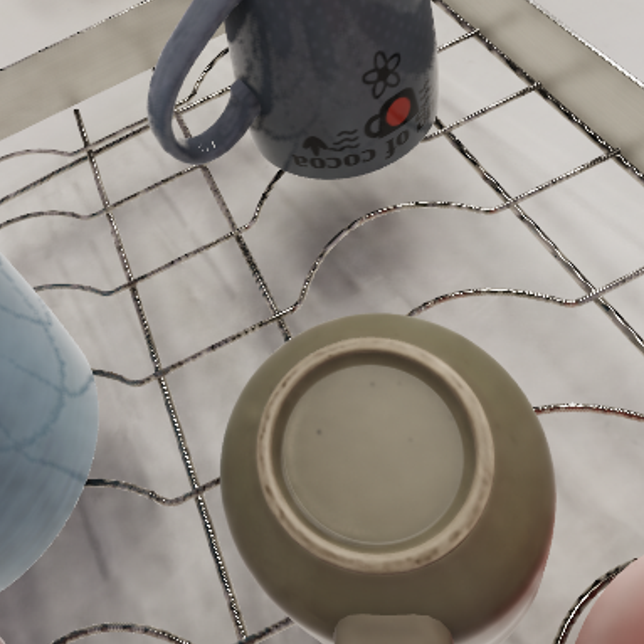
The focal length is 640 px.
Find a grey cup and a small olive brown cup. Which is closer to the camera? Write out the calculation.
Grey cup: pixel (328, 78), depth ~ 18.6 cm
Small olive brown cup: pixel (327, 513), depth ~ 10.9 cm
Depths: 10.9 < 18.6
Answer: small olive brown cup
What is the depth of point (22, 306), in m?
0.157
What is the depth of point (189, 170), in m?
0.243
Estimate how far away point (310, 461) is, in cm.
11.4
